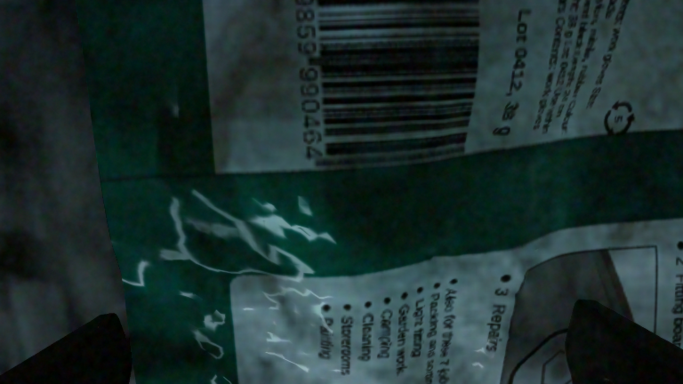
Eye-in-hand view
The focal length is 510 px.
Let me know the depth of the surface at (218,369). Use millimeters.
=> 98mm
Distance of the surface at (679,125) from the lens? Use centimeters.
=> 11.3cm
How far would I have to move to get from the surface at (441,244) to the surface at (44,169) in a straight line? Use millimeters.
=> 77mm
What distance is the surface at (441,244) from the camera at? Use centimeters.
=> 9.7cm
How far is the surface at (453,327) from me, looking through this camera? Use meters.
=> 0.107m
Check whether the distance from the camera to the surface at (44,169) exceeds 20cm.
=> no
